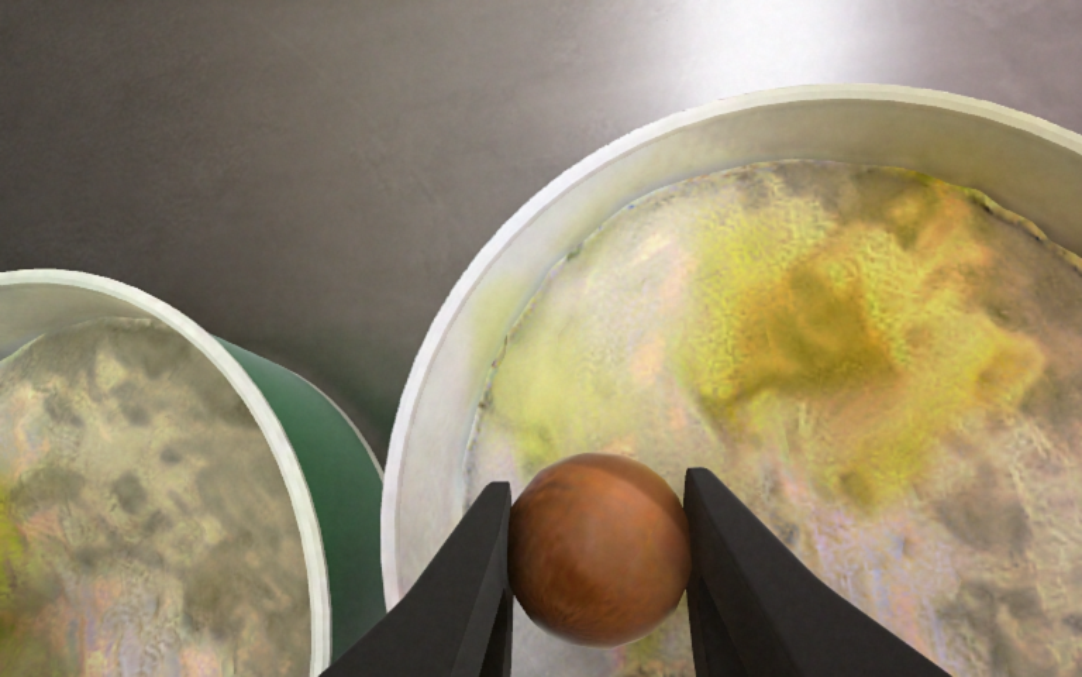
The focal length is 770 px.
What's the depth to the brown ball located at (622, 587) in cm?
9.6 cm
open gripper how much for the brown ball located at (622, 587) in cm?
2.4 cm
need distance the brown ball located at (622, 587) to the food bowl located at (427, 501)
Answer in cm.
7.4 cm
